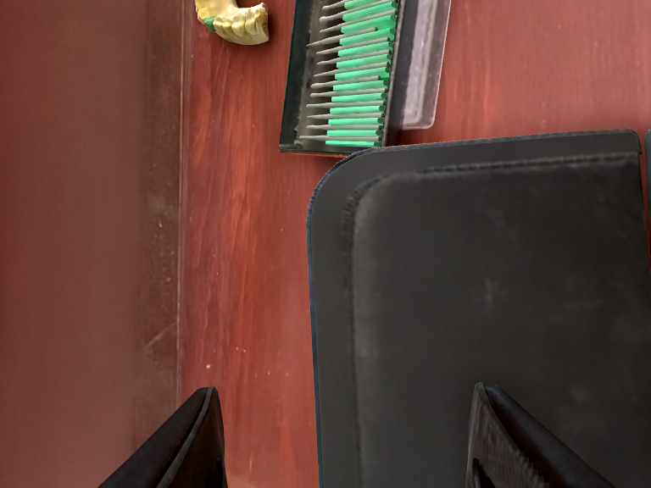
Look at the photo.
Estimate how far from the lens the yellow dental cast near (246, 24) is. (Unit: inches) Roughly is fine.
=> 11 inches.
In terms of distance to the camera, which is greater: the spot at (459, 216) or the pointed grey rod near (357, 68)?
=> The pointed grey rod near (357, 68).
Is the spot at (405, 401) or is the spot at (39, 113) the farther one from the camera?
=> The spot at (39, 113).
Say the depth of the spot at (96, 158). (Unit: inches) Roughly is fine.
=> 12 inches.
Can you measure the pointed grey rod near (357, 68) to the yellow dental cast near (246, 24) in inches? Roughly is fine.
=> 4 inches.
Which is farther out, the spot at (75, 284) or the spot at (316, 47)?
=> The spot at (75, 284).
